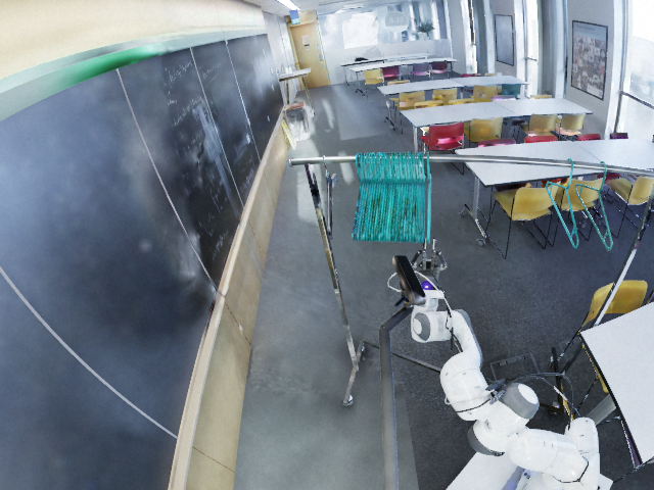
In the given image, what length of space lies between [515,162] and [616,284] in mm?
830

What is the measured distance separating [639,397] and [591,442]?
0.77m

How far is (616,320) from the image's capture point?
121.7cm

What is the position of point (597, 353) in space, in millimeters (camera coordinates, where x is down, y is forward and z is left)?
(520, 1130, -1292)

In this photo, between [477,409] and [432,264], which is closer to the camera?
[477,409]

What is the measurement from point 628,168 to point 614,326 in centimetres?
91.2

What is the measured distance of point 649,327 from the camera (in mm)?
1102

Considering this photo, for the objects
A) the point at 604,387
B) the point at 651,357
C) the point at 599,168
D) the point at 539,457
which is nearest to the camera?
the point at 539,457

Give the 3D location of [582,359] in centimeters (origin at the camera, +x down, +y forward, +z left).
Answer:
(83.4, 176.6, -185.8)

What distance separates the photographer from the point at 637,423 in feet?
2.63

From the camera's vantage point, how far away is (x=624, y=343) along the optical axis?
1.10 metres

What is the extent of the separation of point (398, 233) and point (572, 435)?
84.3 centimetres

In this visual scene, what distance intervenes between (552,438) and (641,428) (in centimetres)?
89.1

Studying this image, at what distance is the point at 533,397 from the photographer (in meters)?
0.61

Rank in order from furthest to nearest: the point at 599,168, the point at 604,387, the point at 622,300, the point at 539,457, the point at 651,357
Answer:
the point at 622,300 → the point at 604,387 → the point at 651,357 → the point at 599,168 → the point at 539,457

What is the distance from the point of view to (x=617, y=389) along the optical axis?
958 mm

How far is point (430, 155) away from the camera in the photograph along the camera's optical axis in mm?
1031

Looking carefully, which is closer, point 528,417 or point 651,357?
point 528,417

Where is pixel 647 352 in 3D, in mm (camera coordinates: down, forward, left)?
(539, 1011, -1603)

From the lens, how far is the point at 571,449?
0.54m

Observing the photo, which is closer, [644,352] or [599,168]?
[599,168]

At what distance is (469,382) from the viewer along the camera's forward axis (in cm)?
70.1

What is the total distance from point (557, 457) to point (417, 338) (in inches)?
24.08
